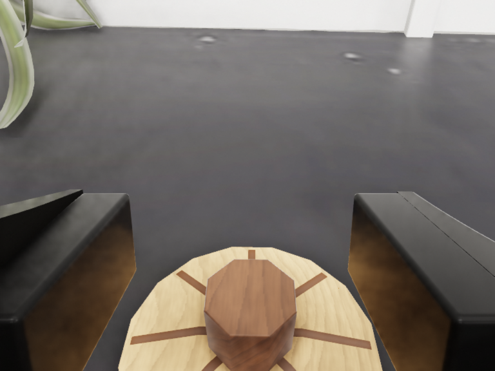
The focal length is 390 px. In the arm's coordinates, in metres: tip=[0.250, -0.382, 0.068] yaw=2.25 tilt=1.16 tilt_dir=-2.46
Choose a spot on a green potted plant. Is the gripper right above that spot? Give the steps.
Green potted plant: at (17, 9)
Spot straight below the gripper: (242, 276)
Gap right in the image ≈ -0.210 m
Gap up in the image ≈ 0.319 m
Image right, in the arm's axes = (cos(yaw), sin(yaw)) = (cos(2.25), sin(2.25)) = (-0.628, 0.778)
Image up, in the arm's axes = (-sin(yaw), cos(yaw)) = (-0.778, -0.628)
Move = gap right * image right + gap up * image up = -0.210 * (-0.628, 0.778) + 0.319 * (-0.778, -0.628) = (-0.116, -0.364) m
Target = tip + move = (0.250, -0.382) + (-0.116, -0.364) = (0.134, -0.746) m
Length of the move = sqrt((-0.116)^2 + (-0.364)^2) = 0.382 m
Lined up (within 0.02 m)? 0.382 >= 0.02, so no
